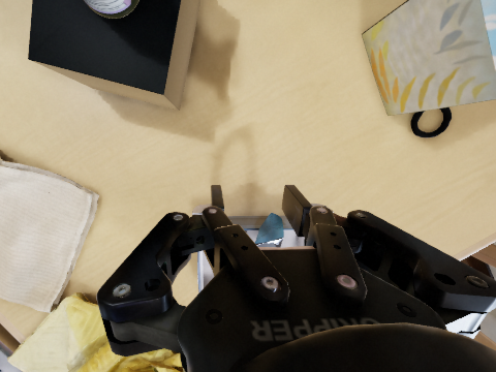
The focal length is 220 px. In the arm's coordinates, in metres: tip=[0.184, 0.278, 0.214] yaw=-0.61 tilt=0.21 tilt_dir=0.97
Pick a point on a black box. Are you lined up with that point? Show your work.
Black box: pixel (154, 42)
Spot straight below the gripper: (231, 169)
Offset right in the picture ≈ -0.080 m
Offset up in the picture ≈ 0.125 m
Picture right, in the arm's axes = (cos(yaw), sin(yaw)) = (cos(-0.61), sin(-0.61)) = (0.820, -0.573)
Picture up, in the arm's axes = (-sin(yaw), cos(yaw)) = (0.573, 0.820)
Move = offset right * picture right + offset up * picture up = -0.080 * (0.820, -0.573) + 0.125 * (0.573, 0.820) = (0.006, 0.148) m
New position = tip + move = (0.184, 0.278) + (0.006, 0.148) = (0.190, 0.426) m
Length of the move = sqrt(0.006^2 + 0.148^2) = 0.148 m
Lined up (within 0.02 m)? 0.148 >= 0.02, so no
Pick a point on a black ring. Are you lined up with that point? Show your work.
Black ring: pixel (423, 133)
Spot straight below the gripper: (231, 169)
Offset right in the picture ≈ 0.275 m
Offset up in the picture ≈ 0.050 m
Picture right, in the arm's axes = (cos(yaw), sin(yaw)) = (cos(-0.61), sin(-0.61)) = (0.820, -0.573)
Picture up, in the arm's axes = (-sin(yaw), cos(yaw)) = (0.573, 0.820)
Move = offset right * picture right + offset up * picture up = 0.275 * (0.820, -0.573) + 0.050 * (0.573, 0.820) = (0.254, -0.117) m
New position = tip + move = (0.184, 0.278) + (0.254, -0.117) = (0.438, 0.161) m
Length of the move = sqrt(0.254^2 + (-0.117)^2) = 0.280 m
Lined up (within 0.02 m)? 0.280 >= 0.02, so no
